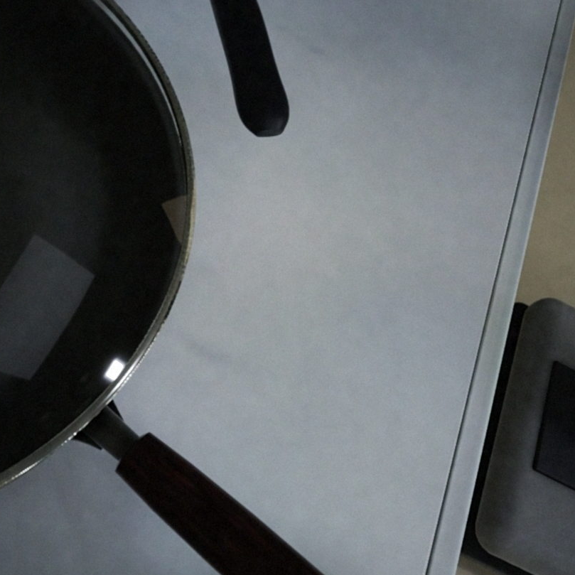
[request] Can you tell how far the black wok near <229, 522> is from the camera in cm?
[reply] Around 29.5 cm
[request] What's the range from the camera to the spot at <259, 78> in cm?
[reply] Around 38.3 cm
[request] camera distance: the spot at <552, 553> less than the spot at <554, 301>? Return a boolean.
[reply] True
